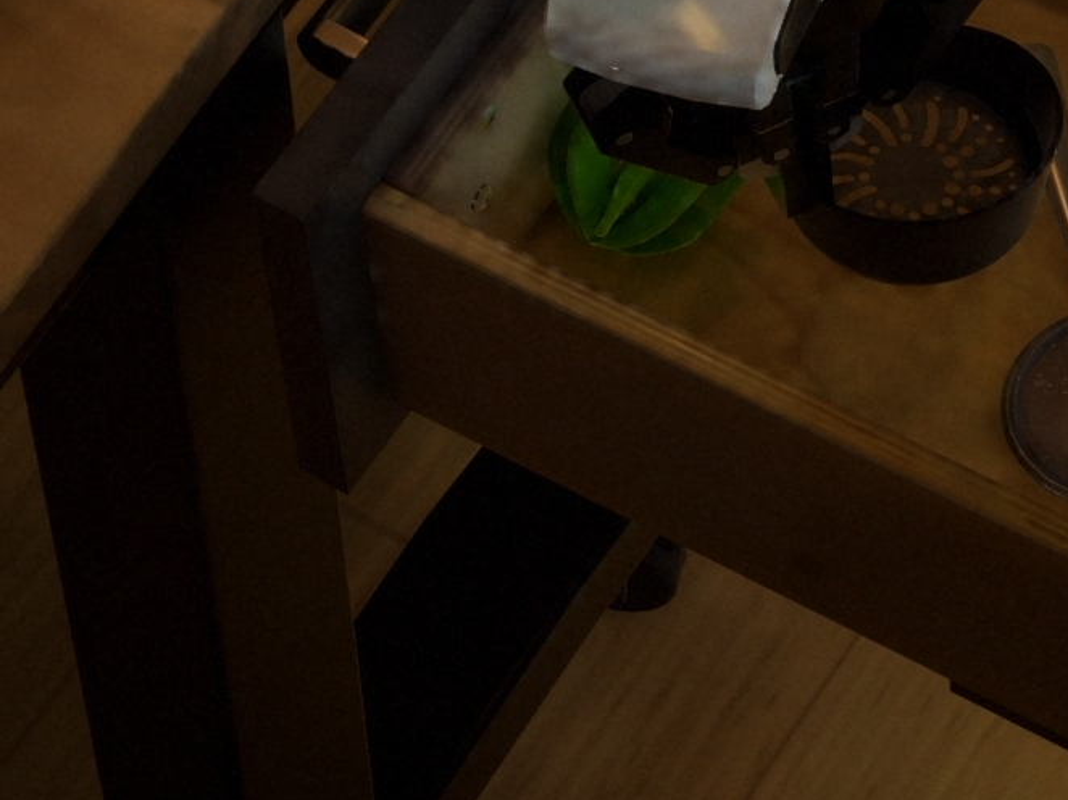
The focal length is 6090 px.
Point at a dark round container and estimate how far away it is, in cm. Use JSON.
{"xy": [968, 239], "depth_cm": 181.6}
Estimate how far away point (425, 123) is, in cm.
182.3
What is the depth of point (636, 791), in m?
2.482
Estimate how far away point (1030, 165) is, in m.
1.857
